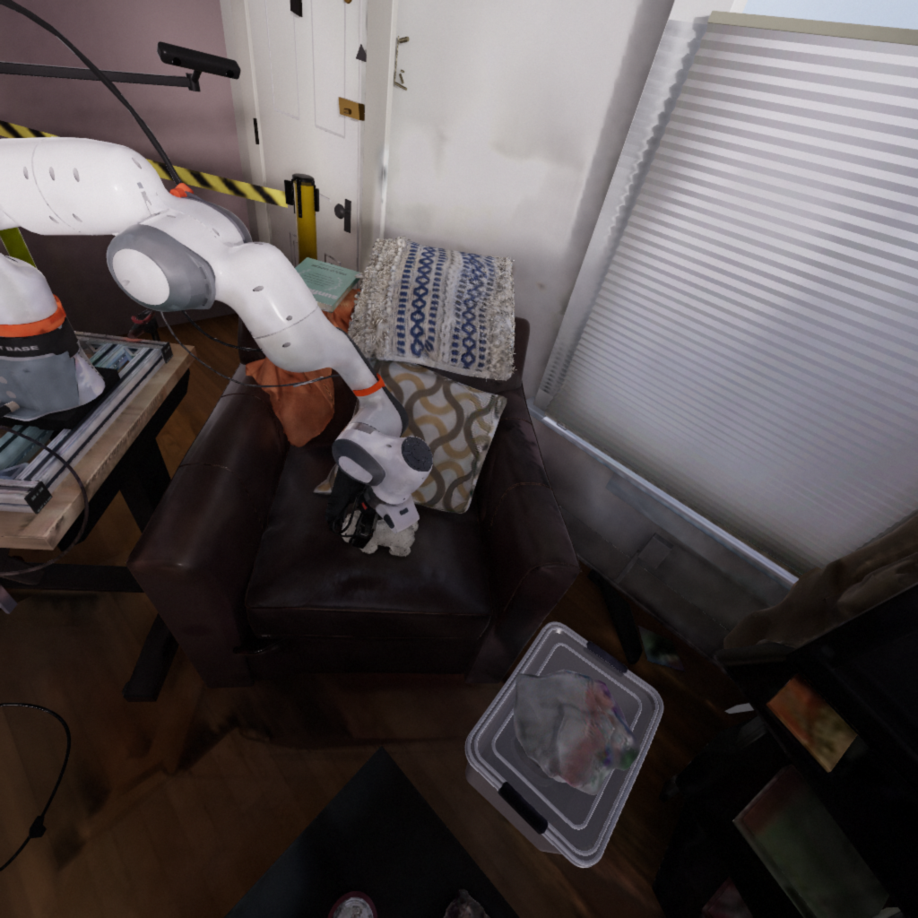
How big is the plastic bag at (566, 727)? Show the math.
Real span ≈ 25.7 cm
Edge pixels: (525, 754), (614, 698)
Apparent span = sqrt((614 - 525)^2 + (754 - 698)^2) = 105 px
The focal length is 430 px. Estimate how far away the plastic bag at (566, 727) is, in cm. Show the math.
Depth = focal length * real span / apparent span = 430 * 25.7 / 105 = 105.2 cm
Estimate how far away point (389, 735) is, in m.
1.178
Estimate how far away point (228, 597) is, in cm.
88.6
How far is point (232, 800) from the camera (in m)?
1.025
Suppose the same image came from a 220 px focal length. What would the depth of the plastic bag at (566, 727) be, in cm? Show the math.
Depth = focal length * real span / apparent span = 220 * 25.7 / 105 = 53.8 cm
